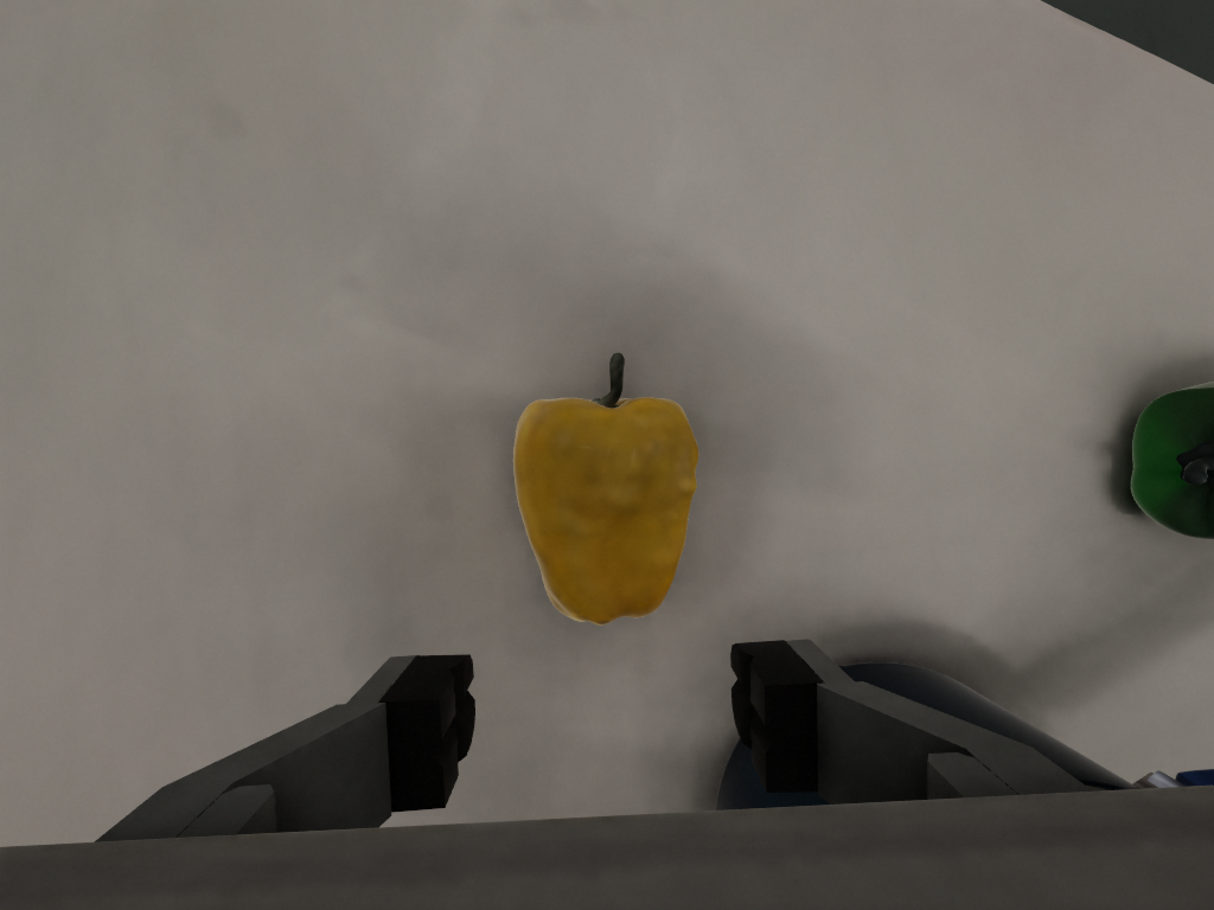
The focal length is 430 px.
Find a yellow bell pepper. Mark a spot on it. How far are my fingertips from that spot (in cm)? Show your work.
Where the fingertips would meet: pixel (603, 679), depth ≈ 8.6 cm
Yellow bell pepper: pixel (624, 510), depth ≈ 14.7 cm
Ahead = object depth − fingertip depth = 14.7 − 8.6 = 6.1 cm
Right of the fingertips ≈ 0.7 cm
Down from the fingertips ≈ -2.6 cm
Straight-line distance = √(ahead² + right² + down²) = √(6.1² + 0.7² + (-2.6)²) = 6.7 cm
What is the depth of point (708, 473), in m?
0.213
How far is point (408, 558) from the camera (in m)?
0.213
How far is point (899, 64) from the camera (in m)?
0.206
